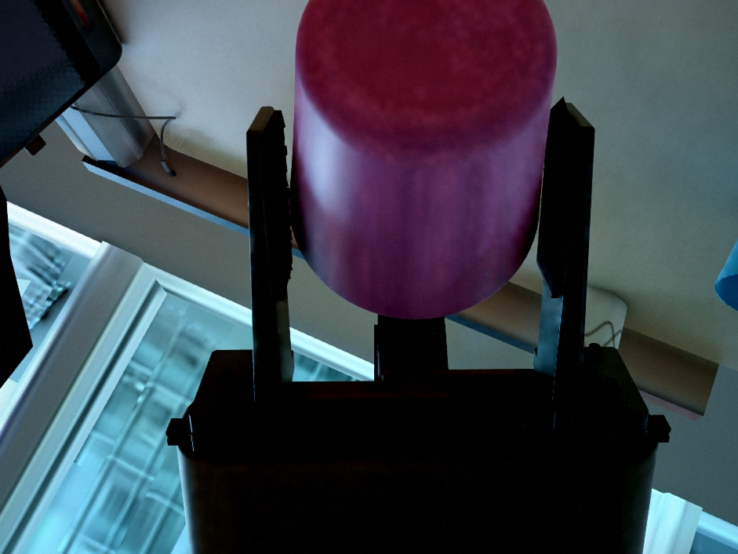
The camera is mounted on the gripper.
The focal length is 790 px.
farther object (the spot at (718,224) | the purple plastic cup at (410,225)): The spot at (718,224).
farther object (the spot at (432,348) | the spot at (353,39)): The spot at (432,348).
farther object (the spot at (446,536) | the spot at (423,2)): The spot at (446,536).
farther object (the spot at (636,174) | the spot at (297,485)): The spot at (636,174).
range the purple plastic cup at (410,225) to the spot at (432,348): 0.102 m.
